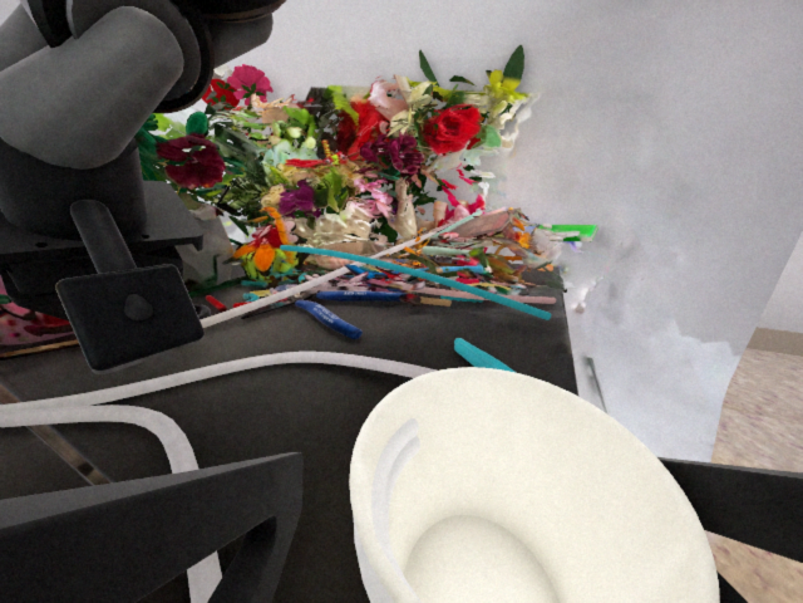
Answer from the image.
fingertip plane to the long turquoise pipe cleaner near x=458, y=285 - 0.167 metres
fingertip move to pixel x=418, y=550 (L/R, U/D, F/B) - Left 0.008 metres, down 0.027 metres, forward 0.012 metres
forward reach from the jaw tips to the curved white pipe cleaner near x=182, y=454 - 0.031 metres
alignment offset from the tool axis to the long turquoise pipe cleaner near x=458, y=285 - Right 0.036 metres, up 0.064 metres
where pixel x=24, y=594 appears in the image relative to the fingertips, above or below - Below
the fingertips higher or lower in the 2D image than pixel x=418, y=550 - Higher
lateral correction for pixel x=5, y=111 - Left 0.165 metres
